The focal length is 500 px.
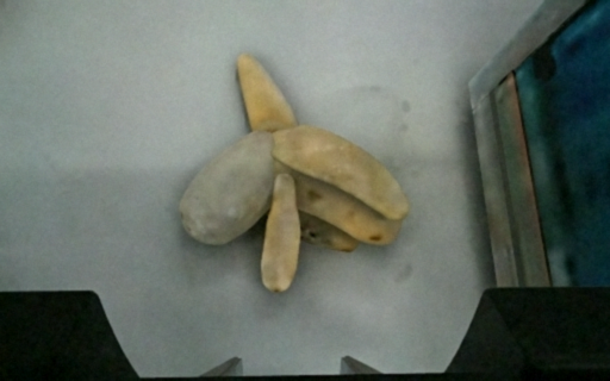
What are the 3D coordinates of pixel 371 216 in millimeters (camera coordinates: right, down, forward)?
(33, 13, 248)

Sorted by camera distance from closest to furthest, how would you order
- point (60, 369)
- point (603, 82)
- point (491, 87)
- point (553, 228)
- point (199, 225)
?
point (60, 369)
point (603, 82)
point (553, 228)
point (199, 225)
point (491, 87)

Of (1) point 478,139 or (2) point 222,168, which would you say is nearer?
(2) point 222,168

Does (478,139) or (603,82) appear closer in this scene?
(603,82)

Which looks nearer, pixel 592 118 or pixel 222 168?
pixel 592 118

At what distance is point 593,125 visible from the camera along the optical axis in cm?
19.4

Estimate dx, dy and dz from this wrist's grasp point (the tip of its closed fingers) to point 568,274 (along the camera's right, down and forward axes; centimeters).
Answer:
(11.2, -2.1, 5.0)

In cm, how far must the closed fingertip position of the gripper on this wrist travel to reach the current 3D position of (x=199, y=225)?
10.2

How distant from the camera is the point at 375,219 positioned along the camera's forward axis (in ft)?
0.817

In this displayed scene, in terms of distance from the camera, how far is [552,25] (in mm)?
222

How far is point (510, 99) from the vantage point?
0.248 m

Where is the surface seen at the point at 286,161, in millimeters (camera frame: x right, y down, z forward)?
(-9, -14, 239)

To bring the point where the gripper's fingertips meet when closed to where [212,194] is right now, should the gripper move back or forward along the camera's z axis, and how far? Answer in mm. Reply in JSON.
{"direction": "forward", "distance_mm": 80}

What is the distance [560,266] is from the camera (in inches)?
8.33

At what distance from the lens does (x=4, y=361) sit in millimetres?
42

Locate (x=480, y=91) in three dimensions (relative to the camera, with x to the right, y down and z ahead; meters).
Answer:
(0.098, -0.056, 0.282)

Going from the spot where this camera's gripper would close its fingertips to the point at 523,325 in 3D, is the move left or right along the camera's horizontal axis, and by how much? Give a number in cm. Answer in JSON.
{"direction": "right", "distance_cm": 2.4}

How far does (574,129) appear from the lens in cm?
20.5

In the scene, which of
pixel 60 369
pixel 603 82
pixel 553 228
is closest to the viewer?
pixel 60 369

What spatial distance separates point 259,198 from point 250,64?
8.8 centimetres

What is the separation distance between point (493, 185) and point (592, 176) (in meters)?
0.073

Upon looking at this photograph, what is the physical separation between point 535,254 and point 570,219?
0.026 m

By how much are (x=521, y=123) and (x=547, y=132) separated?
1.9 centimetres

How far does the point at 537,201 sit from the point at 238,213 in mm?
137

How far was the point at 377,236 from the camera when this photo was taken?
0.253 metres

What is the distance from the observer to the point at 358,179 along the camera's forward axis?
9.32 inches
